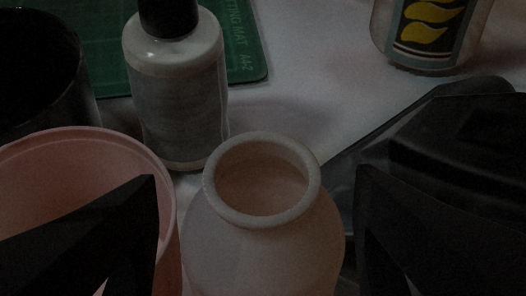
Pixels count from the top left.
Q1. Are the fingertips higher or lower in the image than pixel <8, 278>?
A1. higher

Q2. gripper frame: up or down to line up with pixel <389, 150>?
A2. down

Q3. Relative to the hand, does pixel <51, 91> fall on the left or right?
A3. left

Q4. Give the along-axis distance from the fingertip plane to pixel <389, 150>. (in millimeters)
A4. 60 mm

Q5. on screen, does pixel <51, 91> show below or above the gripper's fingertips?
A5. above

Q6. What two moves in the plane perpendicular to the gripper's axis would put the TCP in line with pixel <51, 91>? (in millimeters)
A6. 85 mm to the left, 30 mm down

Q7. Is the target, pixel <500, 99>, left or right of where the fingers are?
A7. right

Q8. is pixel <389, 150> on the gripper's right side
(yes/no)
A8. yes

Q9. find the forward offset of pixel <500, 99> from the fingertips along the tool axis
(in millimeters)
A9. 61 mm

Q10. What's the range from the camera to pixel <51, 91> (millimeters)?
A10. 242 mm

